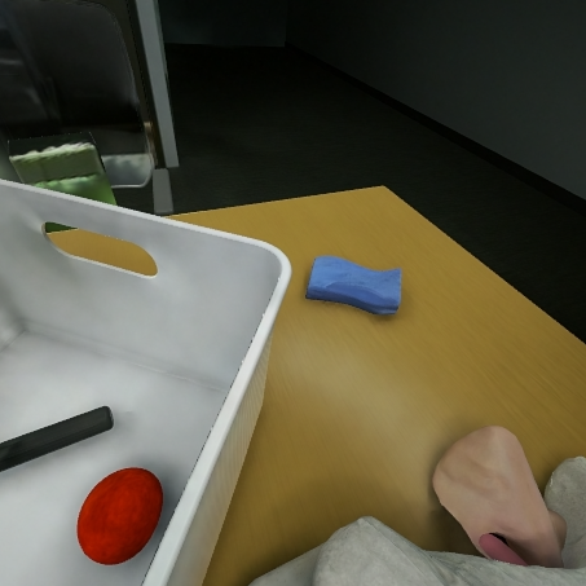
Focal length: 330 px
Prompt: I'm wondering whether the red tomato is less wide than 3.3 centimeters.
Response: No.

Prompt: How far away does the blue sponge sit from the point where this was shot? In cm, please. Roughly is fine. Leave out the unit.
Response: 40

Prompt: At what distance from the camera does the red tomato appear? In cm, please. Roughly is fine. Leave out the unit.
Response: 19

